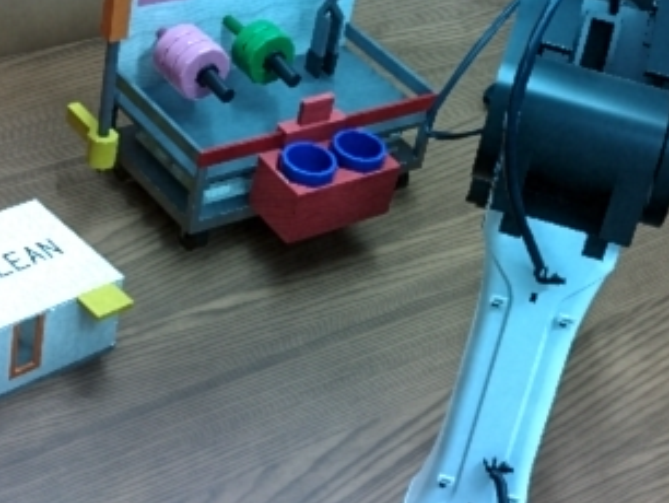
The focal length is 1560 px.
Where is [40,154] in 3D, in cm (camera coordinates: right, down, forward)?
(-24.7, -8.2, 131.2)

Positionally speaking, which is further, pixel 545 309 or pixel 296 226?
pixel 296 226

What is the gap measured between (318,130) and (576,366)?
0.274 meters

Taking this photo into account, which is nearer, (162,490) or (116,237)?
(162,490)

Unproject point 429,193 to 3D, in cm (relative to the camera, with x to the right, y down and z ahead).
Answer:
(8.4, -5.1, 137.1)

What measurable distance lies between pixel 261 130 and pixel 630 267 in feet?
1.125

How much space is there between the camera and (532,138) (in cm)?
69.1

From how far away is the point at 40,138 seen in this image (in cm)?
133.0

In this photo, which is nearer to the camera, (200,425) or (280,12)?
(200,425)

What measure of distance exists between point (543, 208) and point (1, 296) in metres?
0.464

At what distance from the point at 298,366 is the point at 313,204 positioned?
0.128 metres

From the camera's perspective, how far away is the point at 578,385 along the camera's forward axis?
3.920 feet

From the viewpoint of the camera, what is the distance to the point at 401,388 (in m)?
1.156

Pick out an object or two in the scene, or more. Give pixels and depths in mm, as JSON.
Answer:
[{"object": "tumbler", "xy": [361, 151], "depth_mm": 1251}, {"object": "caddy", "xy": [289, 211], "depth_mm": 1190}, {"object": "pink disc", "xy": [200, 51], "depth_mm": 1195}, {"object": "green double disc", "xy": [254, 75], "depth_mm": 1245}]

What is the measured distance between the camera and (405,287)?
1255 mm

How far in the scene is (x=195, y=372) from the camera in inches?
44.45

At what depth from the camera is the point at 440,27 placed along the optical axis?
1626 millimetres

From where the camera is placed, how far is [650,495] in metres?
1.112
